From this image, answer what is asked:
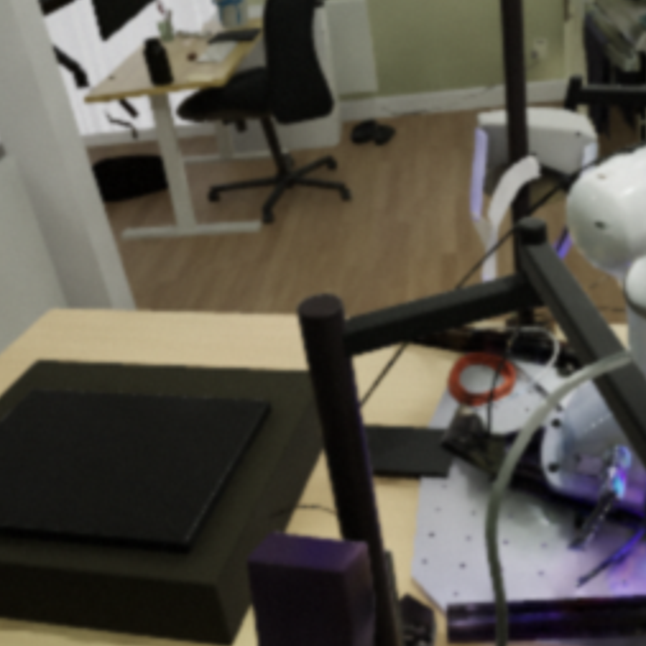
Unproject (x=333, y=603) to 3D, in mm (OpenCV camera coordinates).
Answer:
(10, 208, 682)

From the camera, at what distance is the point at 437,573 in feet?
3.125

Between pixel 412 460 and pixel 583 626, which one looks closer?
pixel 583 626

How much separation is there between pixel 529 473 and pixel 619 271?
0.320 metres

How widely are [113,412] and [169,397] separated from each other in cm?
6.9

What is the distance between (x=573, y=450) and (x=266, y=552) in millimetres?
420

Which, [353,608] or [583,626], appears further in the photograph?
[583,626]

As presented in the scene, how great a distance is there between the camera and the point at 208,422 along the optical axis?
1.080 m

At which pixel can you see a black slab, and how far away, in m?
(52, 445), 1.095 m

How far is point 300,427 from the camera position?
3.561 ft

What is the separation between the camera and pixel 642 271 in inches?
13.66

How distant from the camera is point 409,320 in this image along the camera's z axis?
616 millimetres

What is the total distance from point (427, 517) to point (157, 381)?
41.5 cm

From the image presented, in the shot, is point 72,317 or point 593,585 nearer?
point 593,585

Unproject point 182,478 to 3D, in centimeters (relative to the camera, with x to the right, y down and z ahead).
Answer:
(-15.0, 16.7, 100.0)

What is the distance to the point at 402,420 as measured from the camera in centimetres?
119.9

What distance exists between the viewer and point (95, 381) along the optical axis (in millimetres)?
1236

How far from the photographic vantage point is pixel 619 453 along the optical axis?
2.972 ft
